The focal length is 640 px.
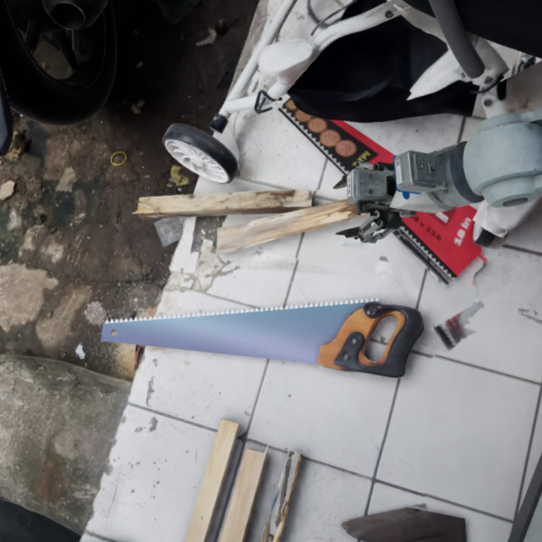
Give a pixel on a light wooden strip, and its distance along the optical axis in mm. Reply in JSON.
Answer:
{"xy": [198, 521], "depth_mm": 921}

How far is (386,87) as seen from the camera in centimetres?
97.3

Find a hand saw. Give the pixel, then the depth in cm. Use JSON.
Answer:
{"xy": [297, 337], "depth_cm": 98.5}

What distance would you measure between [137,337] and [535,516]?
61.9 cm

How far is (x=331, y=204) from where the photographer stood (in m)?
1.00

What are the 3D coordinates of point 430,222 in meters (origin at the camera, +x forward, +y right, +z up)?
(1.007, 0.252, 0.076)

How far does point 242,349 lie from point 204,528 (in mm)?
265

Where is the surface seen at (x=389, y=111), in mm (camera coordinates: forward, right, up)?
(978, 183, 245)

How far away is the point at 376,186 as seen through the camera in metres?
0.81

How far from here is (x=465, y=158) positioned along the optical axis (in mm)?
714

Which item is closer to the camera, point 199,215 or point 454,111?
point 454,111

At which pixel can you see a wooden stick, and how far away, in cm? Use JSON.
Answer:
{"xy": [241, 511], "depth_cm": 91.8}

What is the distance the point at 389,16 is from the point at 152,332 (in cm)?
57.8

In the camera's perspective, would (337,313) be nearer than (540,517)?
No

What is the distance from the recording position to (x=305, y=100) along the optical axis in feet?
3.11

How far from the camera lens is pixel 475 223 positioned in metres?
0.99

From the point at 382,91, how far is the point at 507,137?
332 mm

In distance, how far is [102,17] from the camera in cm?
125.0

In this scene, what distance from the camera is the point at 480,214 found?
0.91 meters

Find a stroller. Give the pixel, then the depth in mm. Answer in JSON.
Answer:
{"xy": [439, 44], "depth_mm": 983}

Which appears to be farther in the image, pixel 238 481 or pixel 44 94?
pixel 44 94

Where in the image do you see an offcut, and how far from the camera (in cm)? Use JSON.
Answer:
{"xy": [323, 215], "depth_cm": 100.1}
